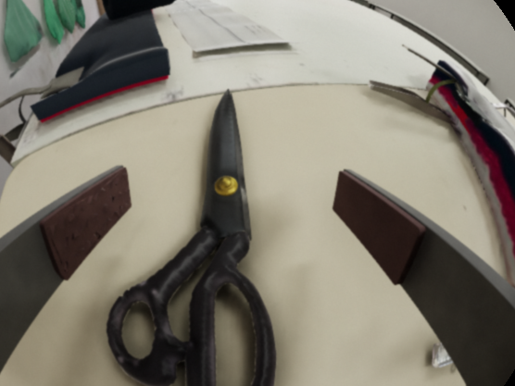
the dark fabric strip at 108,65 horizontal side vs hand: Left.
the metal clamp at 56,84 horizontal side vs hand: Left.
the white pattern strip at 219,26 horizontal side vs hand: Left.
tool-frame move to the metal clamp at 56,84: Left: 231 mm, up: 94 mm, forward: 151 mm.
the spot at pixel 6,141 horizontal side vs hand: Left.
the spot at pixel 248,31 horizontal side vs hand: Right.
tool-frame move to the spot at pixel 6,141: Left: 255 mm, up: 35 mm, forward: 75 mm.
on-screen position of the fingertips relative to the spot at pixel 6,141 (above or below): Below.
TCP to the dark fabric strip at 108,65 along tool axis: 123 mm.
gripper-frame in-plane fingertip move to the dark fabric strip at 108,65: Left: 127 mm, up: 91 mm.
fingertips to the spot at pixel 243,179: 36 mm.
